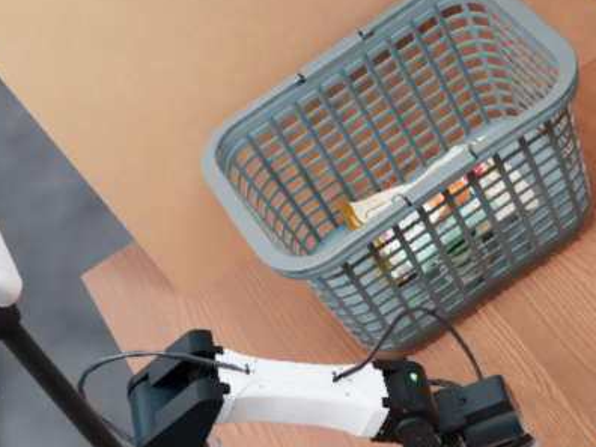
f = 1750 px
Let me know the depth of the grey plastic basket @ (526, 154). [m] Round it. Leave out the unit.
2.0
what depth is the point at (53, 214) at
[m] Round it. Leave out the unit.
3.8
Report the depth value at the point at (423, 209). [m] Round it. Leave out the unit.
2.0
Tell me the distance from the camera to the point at (470, 182). [m] Round it. Leave out the unit.
2.0
